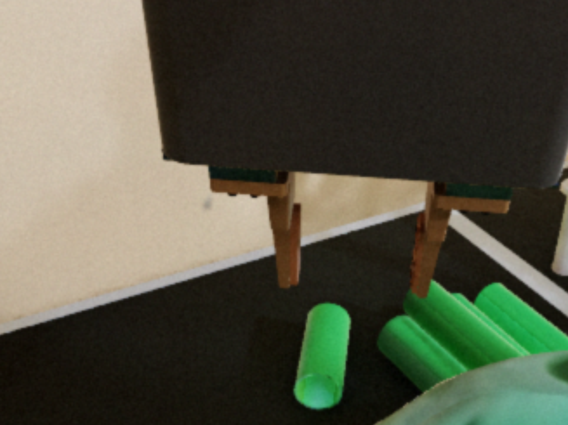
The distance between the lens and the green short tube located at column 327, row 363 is 54.2 centimetres.
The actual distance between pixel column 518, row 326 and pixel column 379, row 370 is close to 10.2 centimetres.
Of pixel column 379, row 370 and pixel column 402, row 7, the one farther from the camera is pixel column 379, row 370.
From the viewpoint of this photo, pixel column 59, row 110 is 59.1 centimetres away.
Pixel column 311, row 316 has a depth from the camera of 58.9 centimetres.
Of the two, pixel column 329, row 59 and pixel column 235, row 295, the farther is pixel column 235, row 295.
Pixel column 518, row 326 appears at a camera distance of 58.1 centimetres.
